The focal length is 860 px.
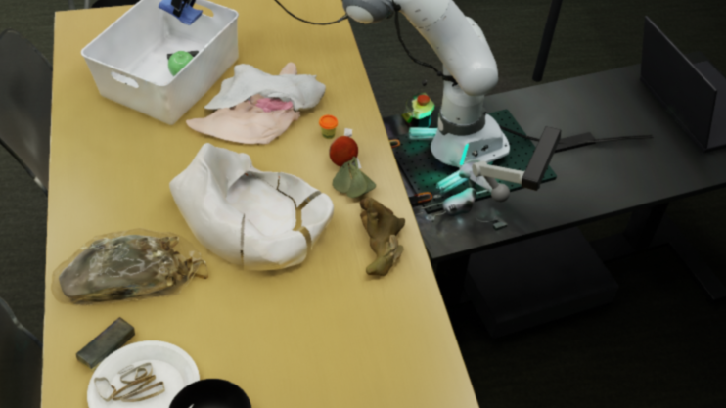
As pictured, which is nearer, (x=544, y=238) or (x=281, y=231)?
(x=281, y=231)

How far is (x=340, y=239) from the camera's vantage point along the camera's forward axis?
2.142m

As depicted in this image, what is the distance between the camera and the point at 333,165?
231.2 cm

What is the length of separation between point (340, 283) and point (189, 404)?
1.528ft

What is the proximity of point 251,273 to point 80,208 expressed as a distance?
0.488 m

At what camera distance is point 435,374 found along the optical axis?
1894 mm

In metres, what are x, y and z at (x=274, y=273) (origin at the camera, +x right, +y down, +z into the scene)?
(-0.213, 0.167, 2.062)

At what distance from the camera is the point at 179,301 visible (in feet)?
6.545

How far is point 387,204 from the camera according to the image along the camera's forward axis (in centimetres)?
222.5

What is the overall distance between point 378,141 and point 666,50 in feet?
2.976

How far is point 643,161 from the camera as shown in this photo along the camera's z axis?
2.523 meters

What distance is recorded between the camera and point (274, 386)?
1.856 metres

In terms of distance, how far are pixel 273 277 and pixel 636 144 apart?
1.212 m

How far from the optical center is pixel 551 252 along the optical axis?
3.019 metres

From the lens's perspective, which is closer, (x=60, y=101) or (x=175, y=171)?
(x=175, y=171)

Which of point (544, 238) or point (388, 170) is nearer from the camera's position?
point (388, 170)

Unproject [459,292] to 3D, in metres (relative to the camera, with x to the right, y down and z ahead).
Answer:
(0.330, 0.302, 2.937)
